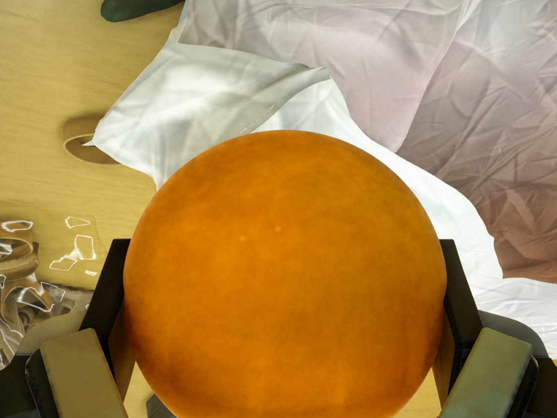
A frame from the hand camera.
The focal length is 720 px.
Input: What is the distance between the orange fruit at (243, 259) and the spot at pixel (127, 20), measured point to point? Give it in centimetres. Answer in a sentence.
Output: The real-world distance between the orange fruit at (243, 259) and the spot at pixel (127, 20) is approximately 23.6 cm.
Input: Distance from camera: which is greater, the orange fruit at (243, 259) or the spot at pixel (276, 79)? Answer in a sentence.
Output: Of the pair the orange fruit at (243, 259) and the spot at pixel (276, 79), the one farther out is the spot at pixel (276, 79).
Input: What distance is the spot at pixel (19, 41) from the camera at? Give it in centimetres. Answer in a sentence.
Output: The spot at pixel (19, 41) has a depth from the camera of 33.2 cm.
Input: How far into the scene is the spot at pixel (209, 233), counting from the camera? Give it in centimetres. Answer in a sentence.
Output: The z-distance from the camera to the spot at pixel (209, 233) is 13.6 cm.
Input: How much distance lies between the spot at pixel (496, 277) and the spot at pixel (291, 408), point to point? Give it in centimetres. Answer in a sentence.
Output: Taking depth into account, the spot at pixel (496, 277) and the spot at pixel (291, 408) are 19.0 cm apart.
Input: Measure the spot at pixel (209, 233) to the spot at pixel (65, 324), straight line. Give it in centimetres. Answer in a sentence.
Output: A string stretched from the spot at pixel (209, 233) to the spot at pixel (65, 324) would measure 3.8 cm.
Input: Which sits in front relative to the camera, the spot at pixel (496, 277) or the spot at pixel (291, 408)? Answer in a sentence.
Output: Between the spot at pixel (496, 277) and the spot at pixel (291, 408), the one closer to the camera is the spot at pixel (291, 408).
